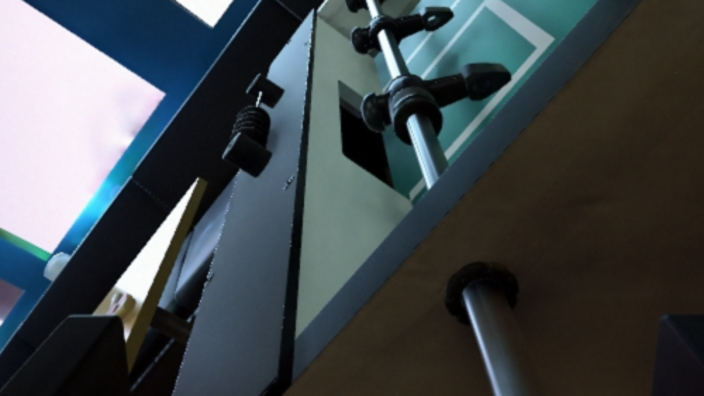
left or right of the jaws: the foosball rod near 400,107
Right, judging by the image.
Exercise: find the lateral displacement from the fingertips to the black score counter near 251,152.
About 11.0 centimetres left, I think.
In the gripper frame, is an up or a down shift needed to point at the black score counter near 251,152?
In gripper coordinates, pointing straight at the black score counter near 251,152 requires the gripper to move down.
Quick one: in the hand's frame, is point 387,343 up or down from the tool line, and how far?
The up/down offset of point 387,343 from the tool axis, in the tool frame, is 8.5 centimetres down.
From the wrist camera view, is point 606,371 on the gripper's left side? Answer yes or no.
No.
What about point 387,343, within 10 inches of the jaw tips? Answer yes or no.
Yes.
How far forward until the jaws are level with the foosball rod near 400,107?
29.9 centimetres in the pointing direction.
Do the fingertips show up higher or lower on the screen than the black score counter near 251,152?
The fingertips are lower in the picture.
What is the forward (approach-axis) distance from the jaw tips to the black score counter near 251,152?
Around 40.0 centimetres to go.
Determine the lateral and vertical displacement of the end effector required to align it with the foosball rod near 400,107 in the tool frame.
The gripper should go 1.0 centimetres right and 2.5 centimetres down.
